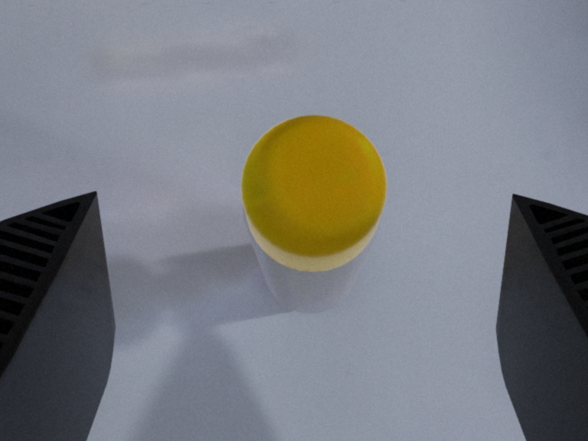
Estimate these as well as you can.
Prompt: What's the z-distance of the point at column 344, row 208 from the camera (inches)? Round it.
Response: 5 inches or so.

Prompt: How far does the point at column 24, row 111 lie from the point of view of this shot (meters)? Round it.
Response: I'd say 0.23 meters.

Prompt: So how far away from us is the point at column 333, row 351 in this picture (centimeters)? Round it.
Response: Roughly 22 centimeters from the viewpoint.

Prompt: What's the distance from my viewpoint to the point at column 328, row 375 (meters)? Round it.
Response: About 0.22 meters from the camera.

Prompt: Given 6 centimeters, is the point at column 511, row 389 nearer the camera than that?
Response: nope

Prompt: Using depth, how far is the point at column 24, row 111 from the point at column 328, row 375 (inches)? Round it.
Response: 4 inches

